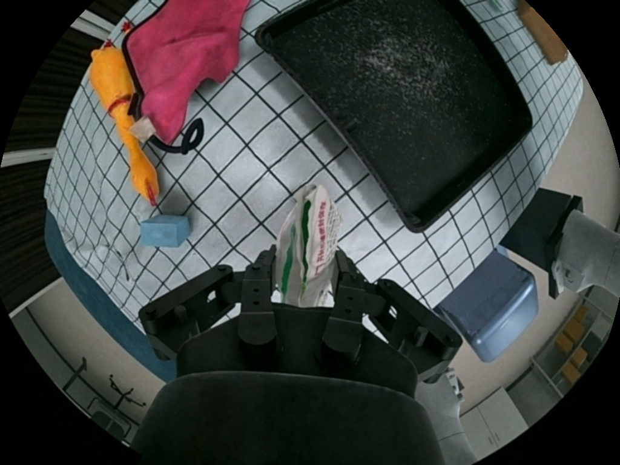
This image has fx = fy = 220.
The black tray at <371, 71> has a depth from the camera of 0.191 metres.
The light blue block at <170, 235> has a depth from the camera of 0.196 metres.
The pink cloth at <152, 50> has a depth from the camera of 0.158 metres.
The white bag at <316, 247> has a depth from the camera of 0.101 metres.
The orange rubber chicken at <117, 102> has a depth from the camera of 0.161 metres.
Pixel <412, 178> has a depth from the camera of 0.229 metres.
